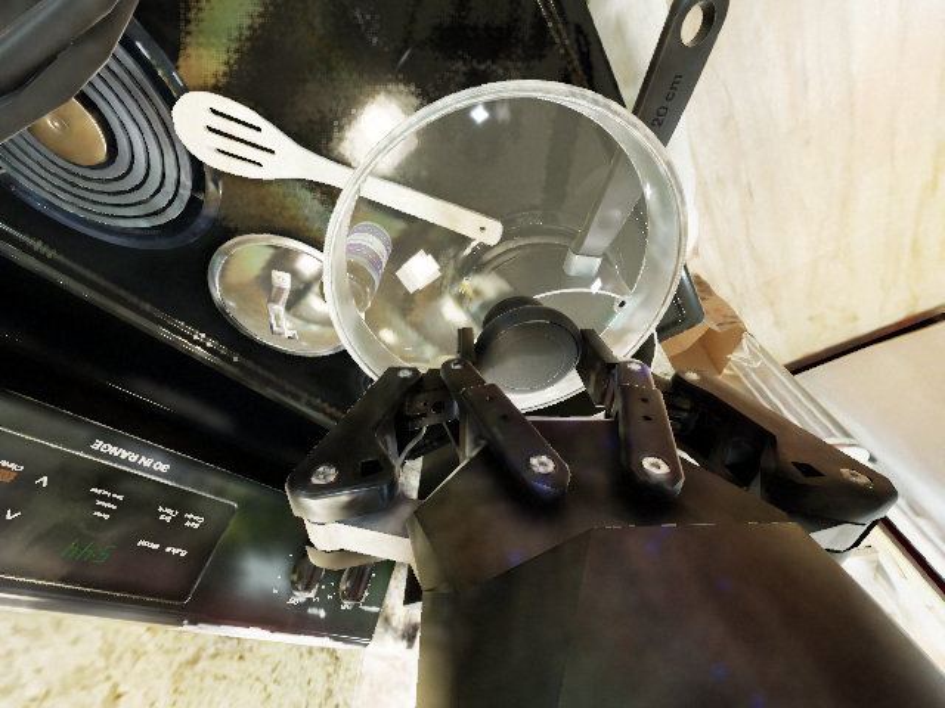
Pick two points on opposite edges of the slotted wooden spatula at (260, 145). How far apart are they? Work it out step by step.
Actual span ≈ 5.5 cm
Endpoints: (245, 176), (271, 124)
Apparent span = sqrt((271 - 245)^2 + (176 - 124)^2) = 58 px
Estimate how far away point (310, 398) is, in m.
0.540
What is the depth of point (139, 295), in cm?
40.7
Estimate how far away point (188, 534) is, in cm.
36.0
